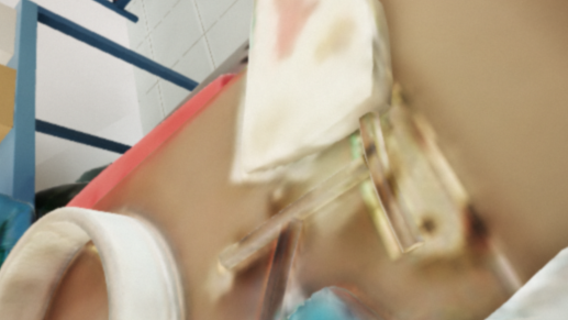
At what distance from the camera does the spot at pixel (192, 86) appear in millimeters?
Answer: 1476
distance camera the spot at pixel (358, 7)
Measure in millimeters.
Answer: 87
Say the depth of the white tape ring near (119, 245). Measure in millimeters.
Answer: 116
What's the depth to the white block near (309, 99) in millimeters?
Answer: 94
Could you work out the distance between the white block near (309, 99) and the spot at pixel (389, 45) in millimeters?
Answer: 22
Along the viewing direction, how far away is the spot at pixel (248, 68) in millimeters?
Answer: 119
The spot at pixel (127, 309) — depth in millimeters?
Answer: 105
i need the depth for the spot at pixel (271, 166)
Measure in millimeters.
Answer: 106
